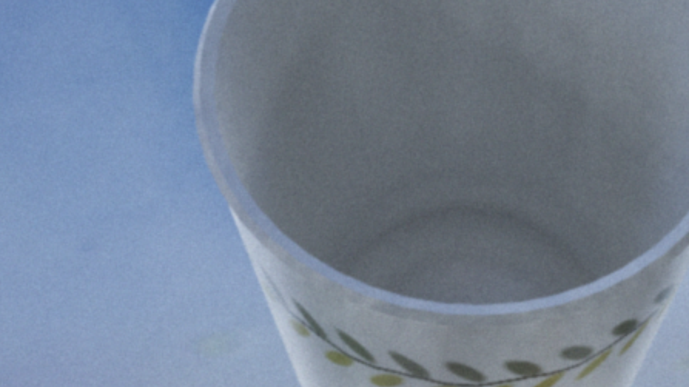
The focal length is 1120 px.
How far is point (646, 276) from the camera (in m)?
0.115
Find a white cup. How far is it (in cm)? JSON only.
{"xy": [544, 119], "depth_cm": 18.7}
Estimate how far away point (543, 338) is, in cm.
11.9
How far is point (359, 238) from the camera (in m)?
0.209
